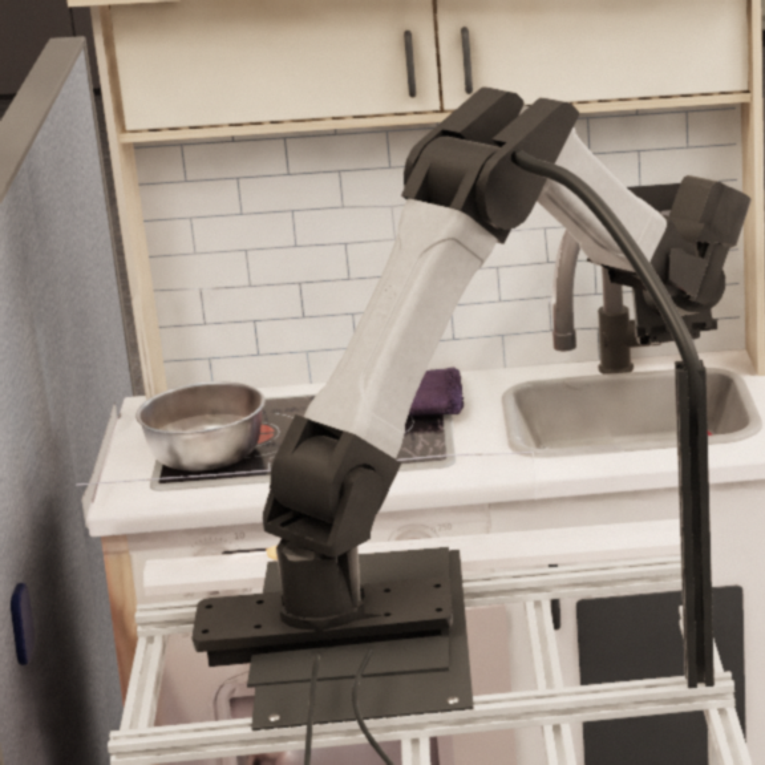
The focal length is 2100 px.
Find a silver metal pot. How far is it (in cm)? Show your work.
Position in the image: (226, 411)
Edges: (143, 432), (261, 419)
Size in pixels = sqrt((261 - 143)**2 + (432 - 419)**2) = 119 px
Physical size ~ 10.7 cm
Depth = focal length * physical size / size in pixels = 2100 * 10.7 / 119 = 188.8 cm
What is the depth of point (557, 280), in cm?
199.6
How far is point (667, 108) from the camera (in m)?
2.088
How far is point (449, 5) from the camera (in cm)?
195.7
